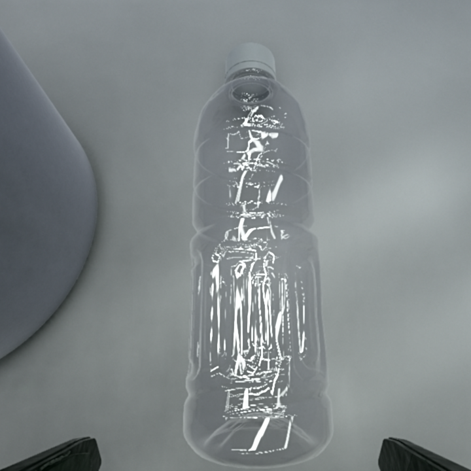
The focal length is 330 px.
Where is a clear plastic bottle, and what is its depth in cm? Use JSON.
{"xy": [242, 329], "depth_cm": 12.8}
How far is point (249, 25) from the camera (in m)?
0.255
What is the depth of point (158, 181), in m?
0.218
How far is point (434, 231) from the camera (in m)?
0.208
